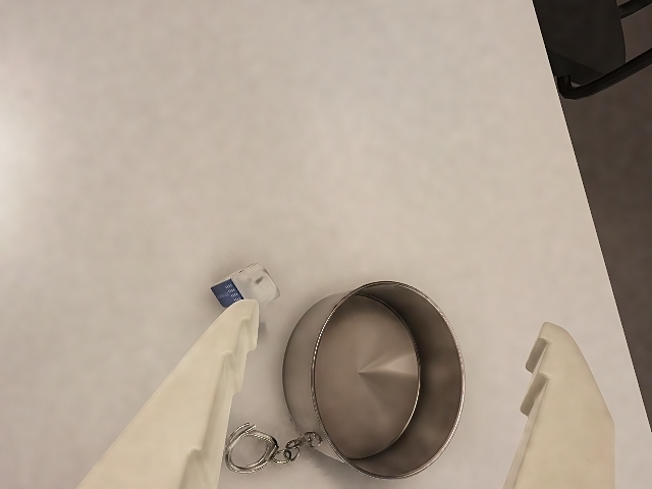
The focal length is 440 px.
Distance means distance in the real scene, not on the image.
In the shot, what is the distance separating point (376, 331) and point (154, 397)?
0.502 ft

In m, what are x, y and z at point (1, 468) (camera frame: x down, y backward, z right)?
(0.072, -0.141, -0.104)

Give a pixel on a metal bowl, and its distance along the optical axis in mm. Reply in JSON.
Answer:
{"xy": [377, 393], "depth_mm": 211}

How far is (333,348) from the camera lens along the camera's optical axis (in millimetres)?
204

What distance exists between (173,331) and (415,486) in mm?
139

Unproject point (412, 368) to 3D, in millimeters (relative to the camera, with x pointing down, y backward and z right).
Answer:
(63, -224, 44)

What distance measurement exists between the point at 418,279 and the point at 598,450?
0.17m

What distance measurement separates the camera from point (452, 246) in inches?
10.31

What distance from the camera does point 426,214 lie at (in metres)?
0.26

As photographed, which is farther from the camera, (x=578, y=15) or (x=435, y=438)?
(x=578, y=15)

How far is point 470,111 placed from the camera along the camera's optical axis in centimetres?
29.7

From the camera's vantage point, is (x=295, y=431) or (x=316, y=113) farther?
(x=316, y=113)

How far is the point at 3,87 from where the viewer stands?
0.540 feet

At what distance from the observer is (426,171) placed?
0.26 m

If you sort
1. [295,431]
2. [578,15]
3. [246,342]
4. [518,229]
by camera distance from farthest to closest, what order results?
[578,15], [518,229], [295,431], [246,342]

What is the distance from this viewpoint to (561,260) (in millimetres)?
312

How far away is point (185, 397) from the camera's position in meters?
0.08

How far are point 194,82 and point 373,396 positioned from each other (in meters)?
0.17
